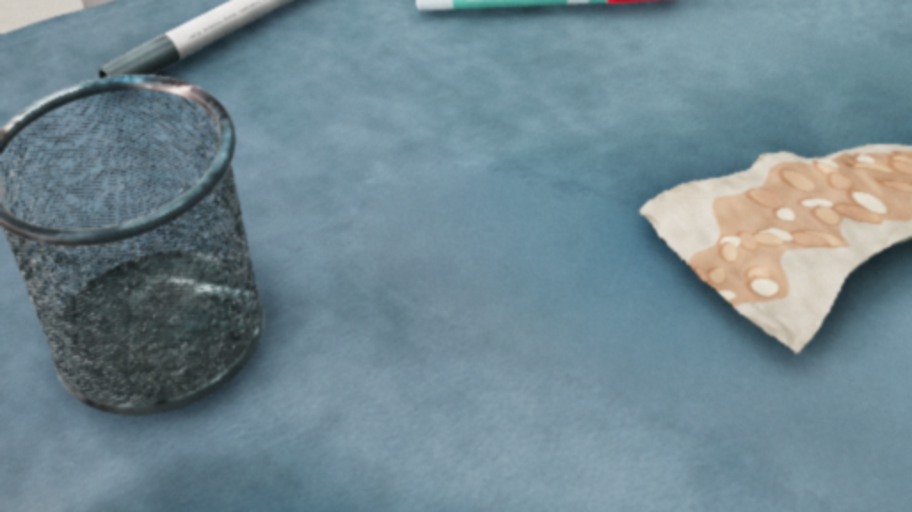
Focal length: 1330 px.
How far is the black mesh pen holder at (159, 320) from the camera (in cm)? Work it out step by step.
Real size ≈ 12.8 cm
Edges: (101, 78), (155, 413)
Apparent size = √((155 - 101)² + (413 - 78)²) = 339 px
Distance from the camera = focal length · real size / apparent size = 1330 · 12.8 / 339 = 50.2 cm
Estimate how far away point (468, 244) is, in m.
0.573
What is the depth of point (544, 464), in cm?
48.5
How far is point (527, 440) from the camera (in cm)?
49.3
